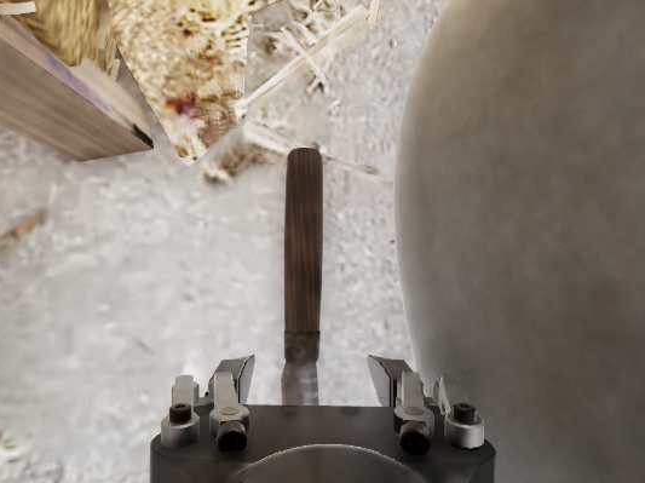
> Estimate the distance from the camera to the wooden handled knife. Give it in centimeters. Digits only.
27.1
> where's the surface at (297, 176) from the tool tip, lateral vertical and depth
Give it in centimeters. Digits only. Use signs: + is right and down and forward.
-0.8, -10.6, 5.1
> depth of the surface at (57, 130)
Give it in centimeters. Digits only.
23.5
